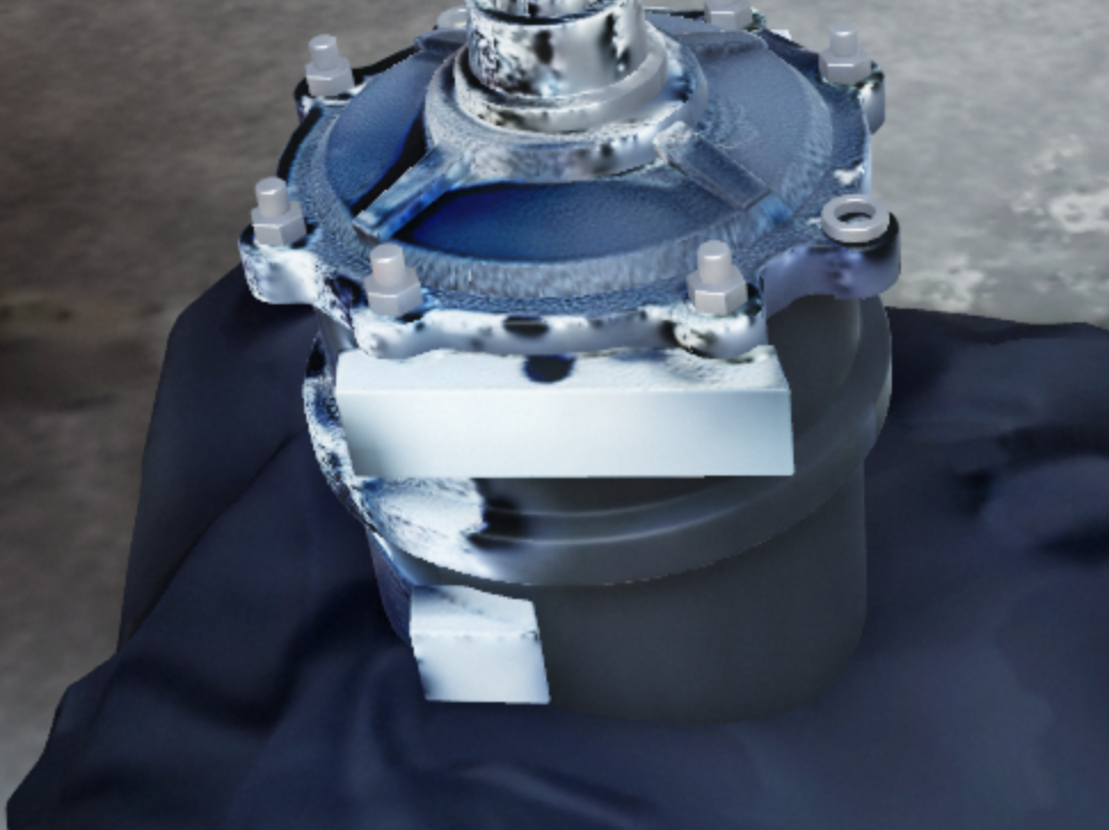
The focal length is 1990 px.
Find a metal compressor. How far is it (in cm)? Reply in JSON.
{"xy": [641, 536], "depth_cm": 44.0}
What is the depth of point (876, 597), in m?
0.554
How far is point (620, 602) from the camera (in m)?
0.461
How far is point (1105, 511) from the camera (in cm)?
56.3
